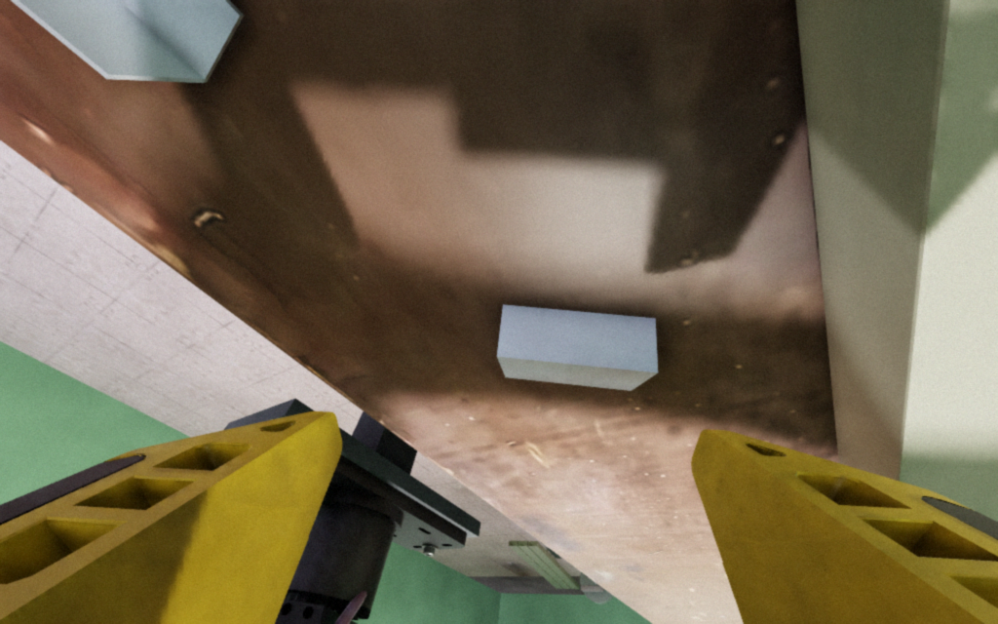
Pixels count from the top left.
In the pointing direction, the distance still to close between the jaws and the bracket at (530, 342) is 4.0 cm.
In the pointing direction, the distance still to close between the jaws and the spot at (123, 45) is 2.8 cm.
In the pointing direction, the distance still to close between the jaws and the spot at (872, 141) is 0.6 cm.
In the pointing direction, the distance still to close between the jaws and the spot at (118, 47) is 2.7 cm.
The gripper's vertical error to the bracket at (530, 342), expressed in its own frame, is 0.5 cm up.
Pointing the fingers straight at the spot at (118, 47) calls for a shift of 9.4 cm left and 9.0 cm up.
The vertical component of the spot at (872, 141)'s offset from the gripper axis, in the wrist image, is 7.0 cm up.
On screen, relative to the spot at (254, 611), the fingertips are higher.
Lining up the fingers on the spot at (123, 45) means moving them 9.4 cm left and 9.0 cm up.
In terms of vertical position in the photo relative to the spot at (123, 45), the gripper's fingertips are further down.
